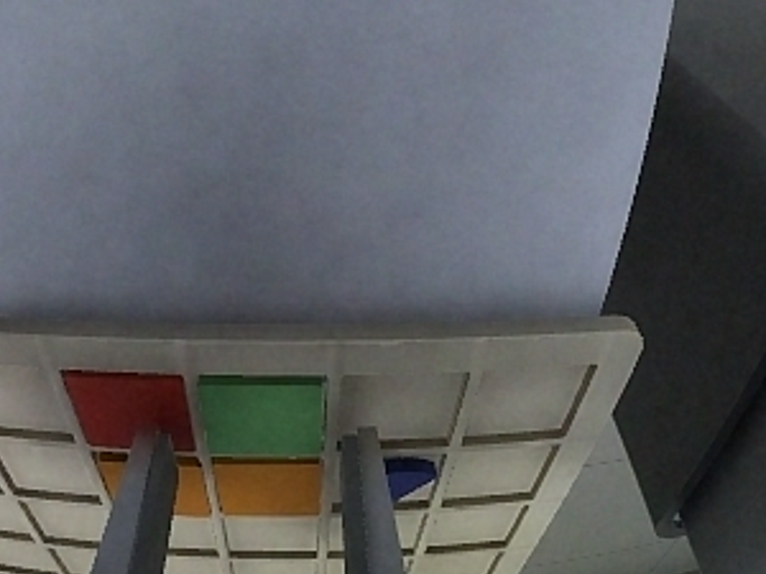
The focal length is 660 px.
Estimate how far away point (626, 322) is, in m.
0.127
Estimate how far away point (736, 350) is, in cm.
17.1
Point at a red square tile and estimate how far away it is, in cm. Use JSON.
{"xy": [95, 401], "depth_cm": 13.3}
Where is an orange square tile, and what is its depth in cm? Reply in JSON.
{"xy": [289, 483], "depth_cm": 15.0}
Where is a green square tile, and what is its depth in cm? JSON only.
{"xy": [297, 399], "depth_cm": 13.1}
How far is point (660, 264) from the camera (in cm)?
22.3
